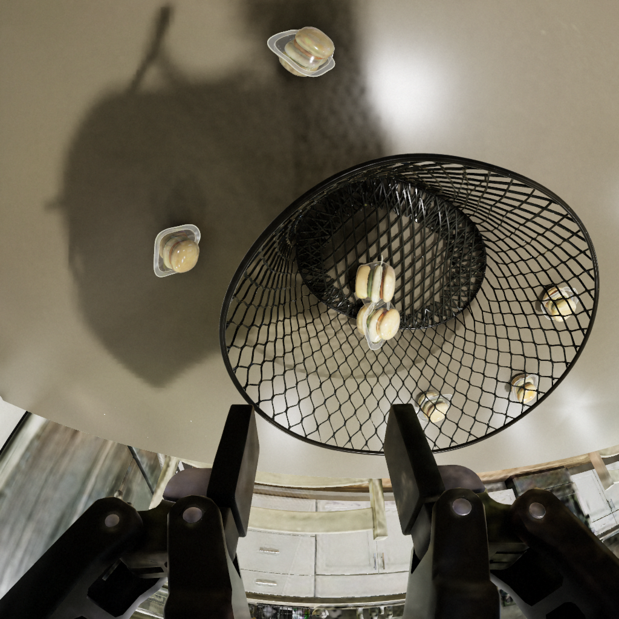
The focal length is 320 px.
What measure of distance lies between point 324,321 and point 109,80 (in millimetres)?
260

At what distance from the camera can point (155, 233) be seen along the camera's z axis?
0.223m

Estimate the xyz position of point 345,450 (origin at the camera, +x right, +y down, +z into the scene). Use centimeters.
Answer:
(2.2, 8.8, 18.4)

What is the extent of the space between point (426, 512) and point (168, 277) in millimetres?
244

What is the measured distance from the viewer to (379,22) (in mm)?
140

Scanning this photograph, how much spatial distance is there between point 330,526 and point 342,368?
0.418m

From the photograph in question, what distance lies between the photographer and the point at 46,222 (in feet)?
0.700

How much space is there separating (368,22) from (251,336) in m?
0.259

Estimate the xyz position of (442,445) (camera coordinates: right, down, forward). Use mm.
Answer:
(172, 175, 360)

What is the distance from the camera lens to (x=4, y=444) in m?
0.383

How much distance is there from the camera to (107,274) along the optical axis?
0.242 m

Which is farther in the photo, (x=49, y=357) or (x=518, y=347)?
(x=49, y=357)

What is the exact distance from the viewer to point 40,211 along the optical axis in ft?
0.680

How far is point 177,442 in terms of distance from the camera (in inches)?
14.68

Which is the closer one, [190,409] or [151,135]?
[151,135]

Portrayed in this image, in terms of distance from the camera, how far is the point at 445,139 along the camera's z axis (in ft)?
0.594

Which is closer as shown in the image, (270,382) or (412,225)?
(412,225)

